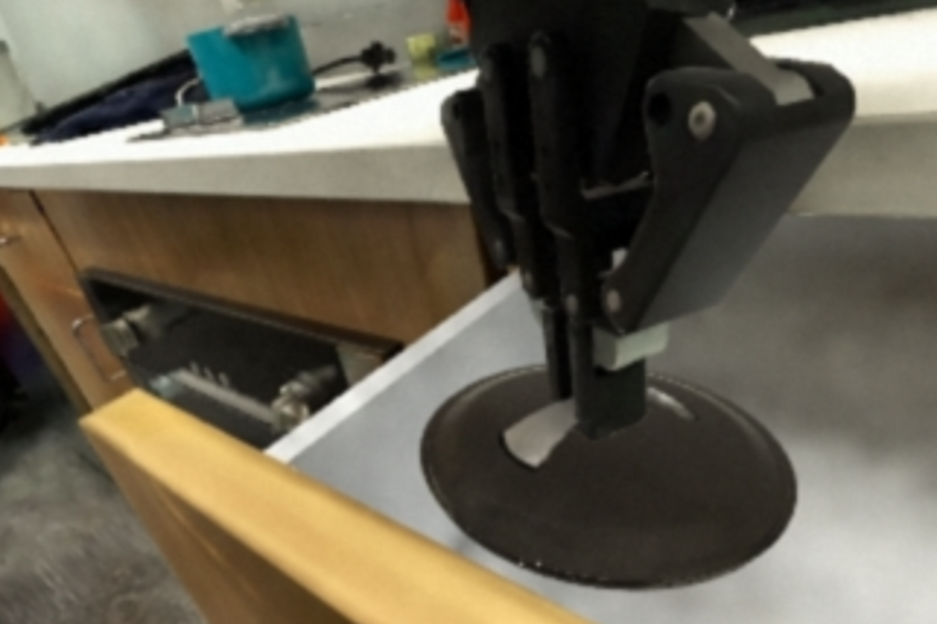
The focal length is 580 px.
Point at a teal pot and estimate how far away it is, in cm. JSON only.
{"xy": [234, 56], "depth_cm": 57.3}
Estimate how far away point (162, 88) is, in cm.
94.2
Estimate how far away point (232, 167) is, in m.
0.385
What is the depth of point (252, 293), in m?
0.508
